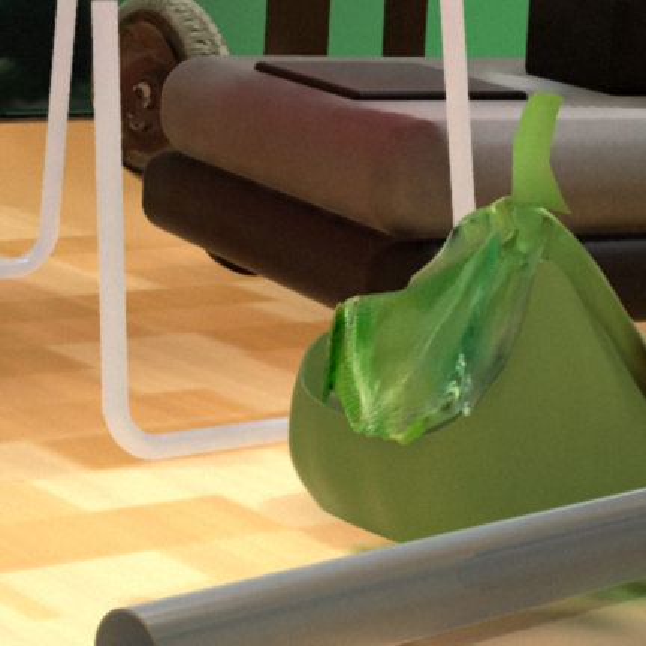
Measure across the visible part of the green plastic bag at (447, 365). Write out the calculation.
Physical size: about 21.5 cm
Endpoints: (288, 442), (611, 288)
Size in pixels = sqrt((611 - 288)^2 + (442 - 288)^2) = 358 px
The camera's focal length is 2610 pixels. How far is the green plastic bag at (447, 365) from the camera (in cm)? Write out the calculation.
Depth = focal length * physical size / size in pixels = 2610 * 21.5 / 358 = 156.7 cm
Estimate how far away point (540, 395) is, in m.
1.449
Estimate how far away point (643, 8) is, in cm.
211.6
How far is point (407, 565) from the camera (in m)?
1.299
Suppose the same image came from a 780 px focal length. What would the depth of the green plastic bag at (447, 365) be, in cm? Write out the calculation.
Depth = focal length * physical size / size in pixels = 780 * 21.5 / 358 = 46.8 cm
